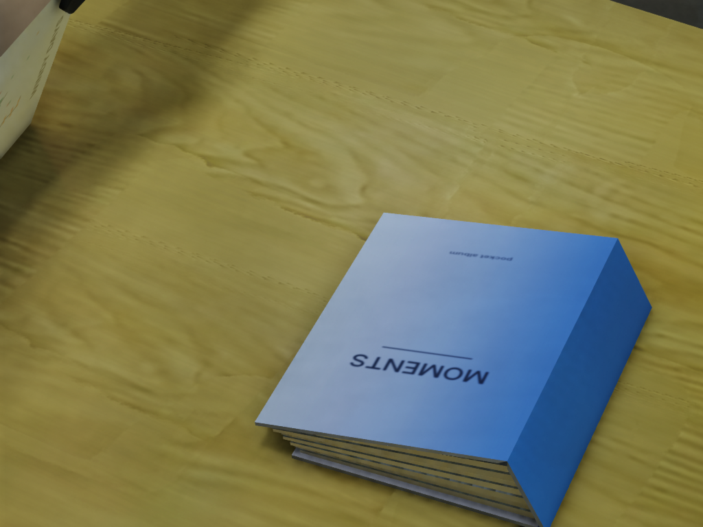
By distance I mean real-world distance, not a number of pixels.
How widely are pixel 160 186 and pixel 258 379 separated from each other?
0.484 feet

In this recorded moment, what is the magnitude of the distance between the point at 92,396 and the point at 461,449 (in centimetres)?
18.2

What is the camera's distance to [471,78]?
120.9 cm

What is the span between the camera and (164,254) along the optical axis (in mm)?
1111

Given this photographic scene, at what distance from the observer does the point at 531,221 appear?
1.123 m

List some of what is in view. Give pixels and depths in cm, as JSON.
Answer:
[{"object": "blue photo album", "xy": [411, 403], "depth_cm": 99.2}]

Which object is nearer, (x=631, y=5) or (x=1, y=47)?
(x=1, y=47)

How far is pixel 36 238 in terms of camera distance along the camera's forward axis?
3.679 feet

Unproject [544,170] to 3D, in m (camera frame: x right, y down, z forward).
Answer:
(0.097, -0.047, 1.152)

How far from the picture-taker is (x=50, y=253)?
1.113 meters

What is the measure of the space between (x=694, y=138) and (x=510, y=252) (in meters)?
0.158

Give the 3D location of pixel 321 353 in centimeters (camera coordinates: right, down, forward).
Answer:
(-1.3, 4.0, 103.0)

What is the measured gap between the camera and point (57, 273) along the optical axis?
110.2 centimetres

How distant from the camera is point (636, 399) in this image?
1031 mm

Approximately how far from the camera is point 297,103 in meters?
1.196

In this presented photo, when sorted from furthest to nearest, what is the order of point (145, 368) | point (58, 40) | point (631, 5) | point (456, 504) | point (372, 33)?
point (631, 5)
point (372, 33)
point (58, 40)
point (145, 368)
point (456, 504)

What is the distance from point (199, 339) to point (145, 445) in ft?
0.232

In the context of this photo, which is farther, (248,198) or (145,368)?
(248,198)
